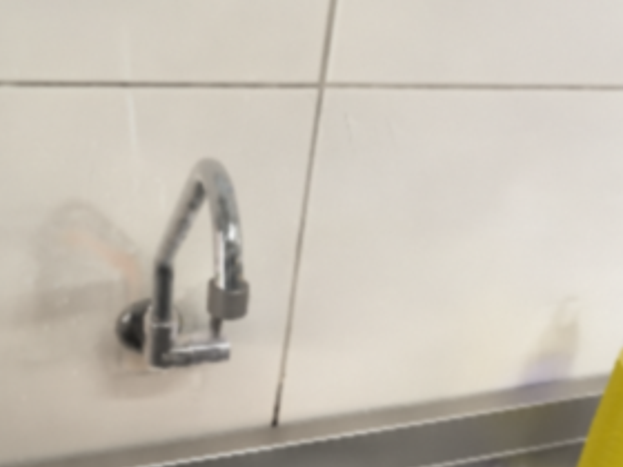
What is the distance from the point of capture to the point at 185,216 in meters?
0.649

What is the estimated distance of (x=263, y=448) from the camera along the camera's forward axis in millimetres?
898

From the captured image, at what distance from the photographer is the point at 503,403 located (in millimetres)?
991

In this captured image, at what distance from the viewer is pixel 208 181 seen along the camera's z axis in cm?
56.4

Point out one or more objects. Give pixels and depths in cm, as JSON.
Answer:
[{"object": "yellow detergent bottle", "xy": [601, 454], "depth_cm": 91.6}, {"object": "chrome wall tap spout", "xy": [228, 283], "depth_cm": 55.2}]

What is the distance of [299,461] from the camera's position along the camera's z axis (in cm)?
92.0

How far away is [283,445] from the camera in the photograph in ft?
2.966

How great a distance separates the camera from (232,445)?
0.895 metres

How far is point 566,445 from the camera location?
103.8cm
